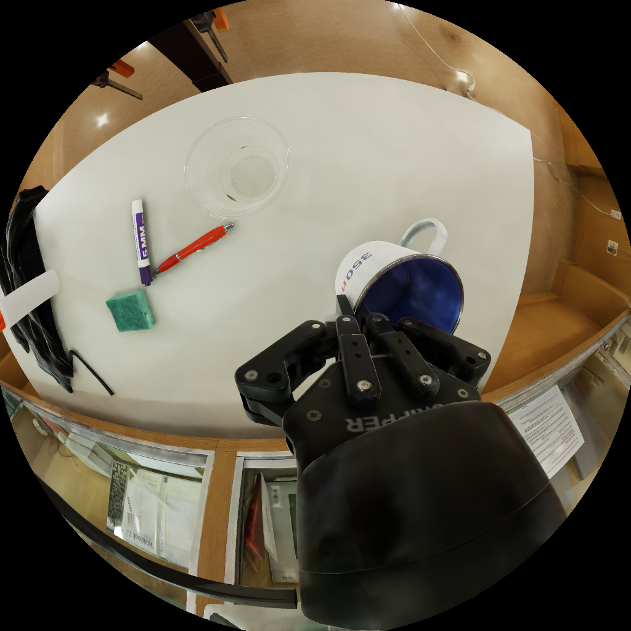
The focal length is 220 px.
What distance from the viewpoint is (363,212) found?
9.55 inches

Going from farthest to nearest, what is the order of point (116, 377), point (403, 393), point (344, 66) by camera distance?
point (344, 66), point (116, 377), point (403, 393)

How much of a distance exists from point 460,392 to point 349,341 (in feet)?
0.18

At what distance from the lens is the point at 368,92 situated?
165 millimetres

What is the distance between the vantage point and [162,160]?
18.4cm

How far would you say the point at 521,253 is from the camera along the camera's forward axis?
0.27 metres

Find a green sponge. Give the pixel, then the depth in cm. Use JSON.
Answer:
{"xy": [131, 304], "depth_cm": 25.3}

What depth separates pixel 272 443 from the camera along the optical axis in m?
0.32

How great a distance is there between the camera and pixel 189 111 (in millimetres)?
158

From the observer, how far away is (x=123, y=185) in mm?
187

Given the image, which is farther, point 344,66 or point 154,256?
point 344,66

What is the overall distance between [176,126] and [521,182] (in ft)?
1.71

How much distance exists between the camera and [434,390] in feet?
0.23

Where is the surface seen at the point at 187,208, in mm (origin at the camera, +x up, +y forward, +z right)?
(132, 221, -159)

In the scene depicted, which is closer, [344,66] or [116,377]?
[116,377]

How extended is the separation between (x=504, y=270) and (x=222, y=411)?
59.8 centimetres

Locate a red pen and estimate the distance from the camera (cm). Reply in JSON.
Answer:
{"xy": [221, 232], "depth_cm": 23.0}

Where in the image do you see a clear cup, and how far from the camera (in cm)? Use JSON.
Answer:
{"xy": [244, 166], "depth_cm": 20.4}

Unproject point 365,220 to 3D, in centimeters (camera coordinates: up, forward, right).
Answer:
(11.5, 24.7, 6.1)

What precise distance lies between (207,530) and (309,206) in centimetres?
44.8
